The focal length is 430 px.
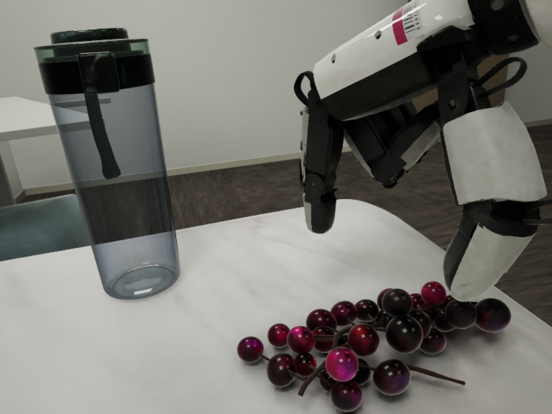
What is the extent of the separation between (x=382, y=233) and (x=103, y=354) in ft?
0.929

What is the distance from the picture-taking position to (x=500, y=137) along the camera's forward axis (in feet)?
0.636

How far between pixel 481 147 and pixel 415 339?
0.385ft

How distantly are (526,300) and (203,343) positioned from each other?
1.546 metres

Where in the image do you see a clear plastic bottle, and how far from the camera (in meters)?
[97, 100], 0.299 meters

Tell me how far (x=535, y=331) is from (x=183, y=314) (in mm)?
256

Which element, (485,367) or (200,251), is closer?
(485,367)

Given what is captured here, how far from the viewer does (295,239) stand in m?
0.453

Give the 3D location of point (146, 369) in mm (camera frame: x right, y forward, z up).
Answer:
(-85, 288, -107)

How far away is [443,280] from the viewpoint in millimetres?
360

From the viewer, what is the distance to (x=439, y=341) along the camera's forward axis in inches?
10.69

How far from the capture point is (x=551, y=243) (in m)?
1.886

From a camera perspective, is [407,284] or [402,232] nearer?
[407,284]

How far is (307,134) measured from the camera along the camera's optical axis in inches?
10.90

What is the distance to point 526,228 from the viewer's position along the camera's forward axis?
0.200 metres

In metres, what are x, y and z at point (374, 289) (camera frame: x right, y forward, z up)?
(0.081, 0.356, -0.067)

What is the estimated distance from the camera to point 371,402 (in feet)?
0.815

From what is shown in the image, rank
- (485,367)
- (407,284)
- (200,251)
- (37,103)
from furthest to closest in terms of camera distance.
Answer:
(37,103), (200,251), (407,284), (485,367)
